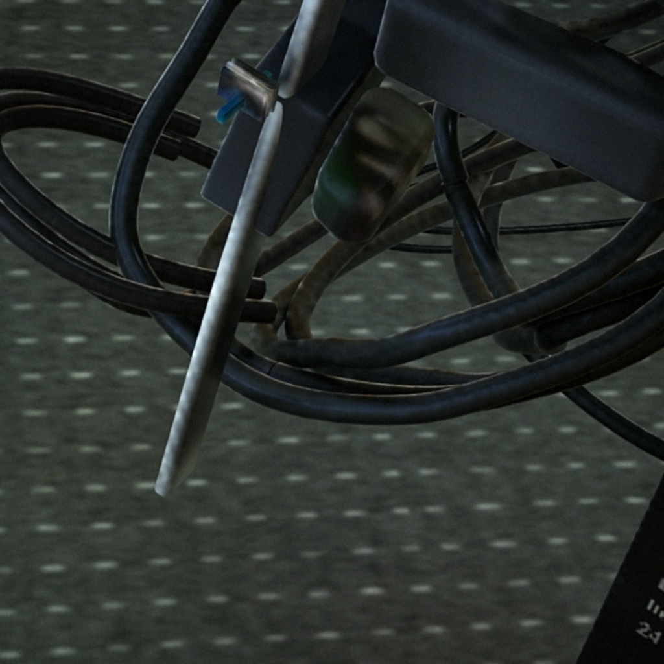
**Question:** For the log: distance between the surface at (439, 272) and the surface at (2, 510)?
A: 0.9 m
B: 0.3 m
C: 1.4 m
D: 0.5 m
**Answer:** B

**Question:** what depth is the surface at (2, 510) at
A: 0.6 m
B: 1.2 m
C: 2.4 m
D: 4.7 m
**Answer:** B

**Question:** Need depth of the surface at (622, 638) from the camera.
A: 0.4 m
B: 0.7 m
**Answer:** B

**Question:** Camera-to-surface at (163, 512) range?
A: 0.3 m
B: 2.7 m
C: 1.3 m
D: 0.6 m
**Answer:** C

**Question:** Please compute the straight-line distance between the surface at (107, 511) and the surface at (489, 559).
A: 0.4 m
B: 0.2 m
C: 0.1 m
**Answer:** B

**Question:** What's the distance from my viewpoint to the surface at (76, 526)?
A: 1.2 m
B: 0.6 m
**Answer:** A

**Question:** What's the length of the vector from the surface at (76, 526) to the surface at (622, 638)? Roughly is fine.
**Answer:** 0.6 m

